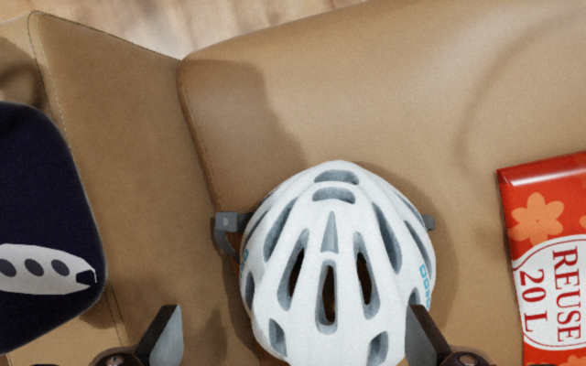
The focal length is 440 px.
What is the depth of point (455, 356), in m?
0.124
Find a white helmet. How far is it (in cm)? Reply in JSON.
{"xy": [371, 220], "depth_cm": 39.5}
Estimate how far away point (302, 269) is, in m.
0.400
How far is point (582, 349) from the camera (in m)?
0.521
